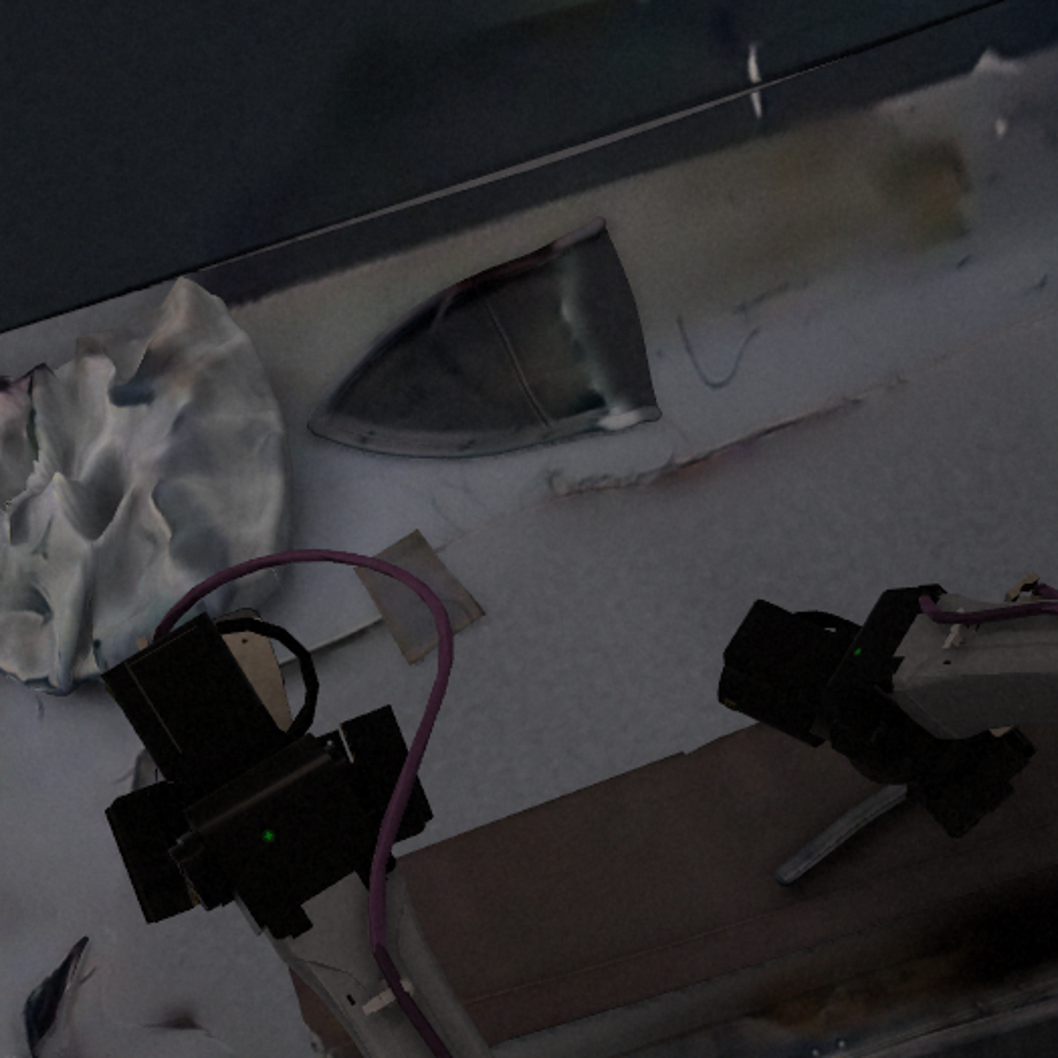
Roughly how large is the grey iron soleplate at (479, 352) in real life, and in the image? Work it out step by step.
Actual size ≈ 19.8 cm
Edges: (325, 389), (637, 316)
Size in the image = √((637 − 325)² + (389 − 316)²) = 320 px
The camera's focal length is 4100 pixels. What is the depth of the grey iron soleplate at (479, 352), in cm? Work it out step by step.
Distance = focal length × actual size / size in the image = 4100 × 19.8 / 320 = 253.7 cm
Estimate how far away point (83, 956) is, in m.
2.375
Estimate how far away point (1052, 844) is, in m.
2.335
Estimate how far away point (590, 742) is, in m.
2.402
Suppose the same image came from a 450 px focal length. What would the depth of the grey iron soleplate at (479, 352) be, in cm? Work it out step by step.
Distance = focal length × actual size / size in the image = 450 × 19.8 / 320 = 27.8 cm
